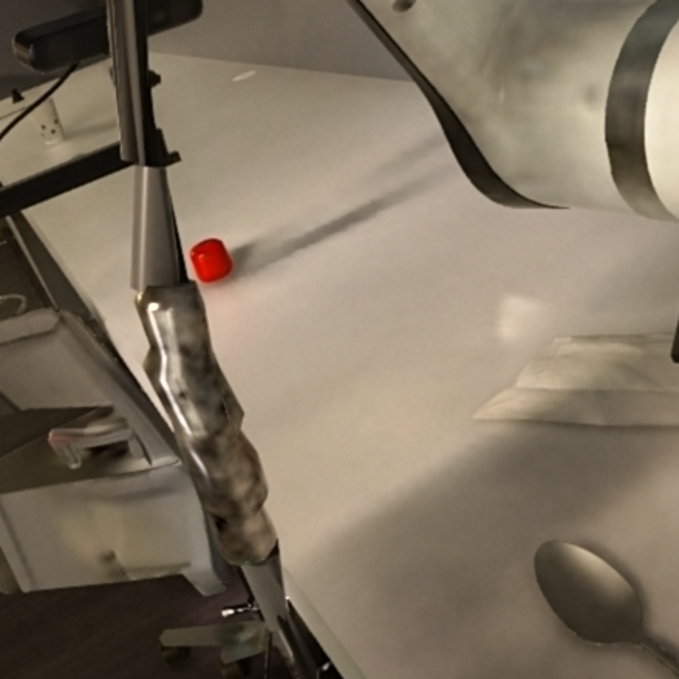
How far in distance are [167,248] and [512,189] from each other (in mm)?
309

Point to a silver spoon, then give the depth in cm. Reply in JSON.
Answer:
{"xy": [590, 586], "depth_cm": 56.3}

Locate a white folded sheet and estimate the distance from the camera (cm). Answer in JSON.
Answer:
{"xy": [622, 379], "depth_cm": 74.9}

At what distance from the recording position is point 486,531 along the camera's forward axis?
0.649 meters

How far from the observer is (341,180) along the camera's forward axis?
144.6 centimetres

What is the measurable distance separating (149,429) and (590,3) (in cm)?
112.0

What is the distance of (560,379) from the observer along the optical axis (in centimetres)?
77.7

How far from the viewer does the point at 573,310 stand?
0.876 m

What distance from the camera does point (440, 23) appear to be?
39.2cm

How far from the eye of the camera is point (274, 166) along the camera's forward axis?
5.378 feet

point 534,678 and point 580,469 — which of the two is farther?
point 580,469

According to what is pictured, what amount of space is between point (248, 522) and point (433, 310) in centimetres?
79.2

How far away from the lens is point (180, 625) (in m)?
2.292

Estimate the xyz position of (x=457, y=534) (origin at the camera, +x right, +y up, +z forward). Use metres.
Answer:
(0.083, -0.138, 0.656)

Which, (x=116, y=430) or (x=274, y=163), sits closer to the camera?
(x=116, y=430)

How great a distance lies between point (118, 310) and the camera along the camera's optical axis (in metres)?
1.266

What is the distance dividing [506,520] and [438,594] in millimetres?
78

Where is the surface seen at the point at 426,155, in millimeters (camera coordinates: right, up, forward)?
(130, 279, 1416)

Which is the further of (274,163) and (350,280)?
(274,163)
